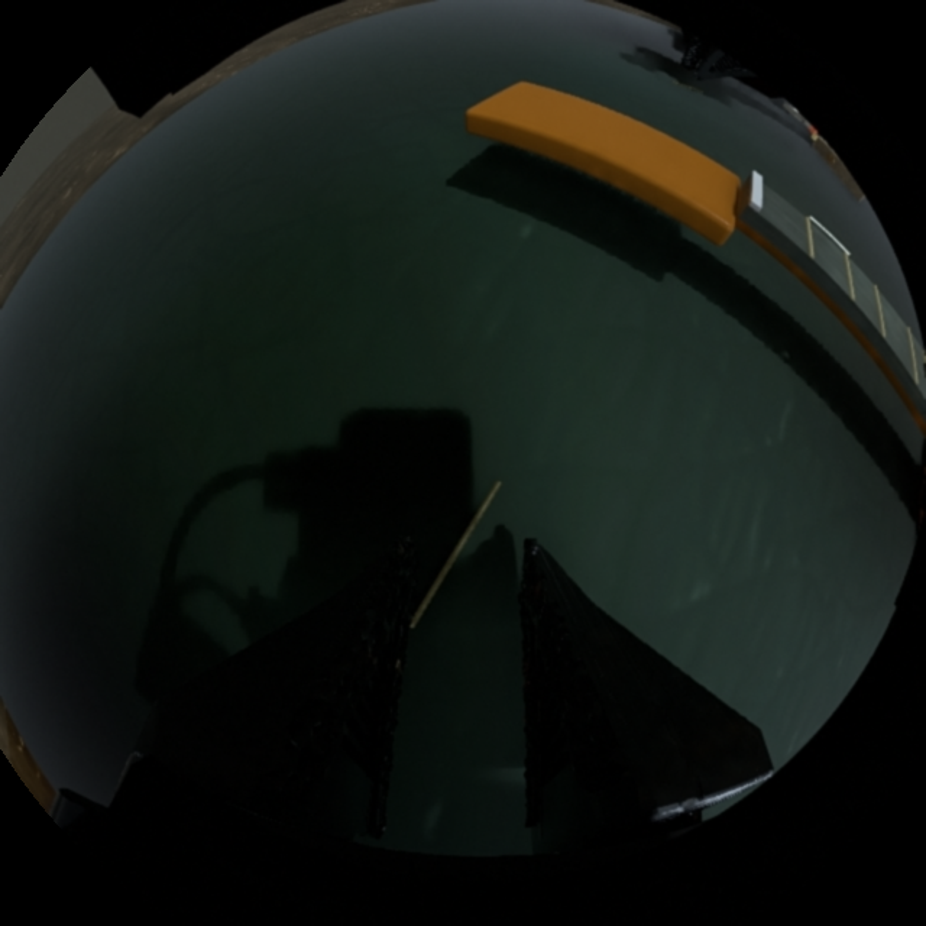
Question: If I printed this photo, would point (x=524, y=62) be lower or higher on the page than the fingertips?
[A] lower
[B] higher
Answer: B

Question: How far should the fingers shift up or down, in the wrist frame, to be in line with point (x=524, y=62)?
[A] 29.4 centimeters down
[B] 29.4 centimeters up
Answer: B

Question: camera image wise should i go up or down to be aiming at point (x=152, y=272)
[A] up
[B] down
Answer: A

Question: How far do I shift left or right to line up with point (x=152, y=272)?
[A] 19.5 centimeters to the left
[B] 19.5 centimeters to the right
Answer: A

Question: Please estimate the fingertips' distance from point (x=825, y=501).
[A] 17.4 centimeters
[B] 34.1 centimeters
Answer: A

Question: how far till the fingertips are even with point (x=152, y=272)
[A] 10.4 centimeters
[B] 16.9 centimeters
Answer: A

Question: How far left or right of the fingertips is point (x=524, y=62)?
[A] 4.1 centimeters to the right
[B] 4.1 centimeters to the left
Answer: A

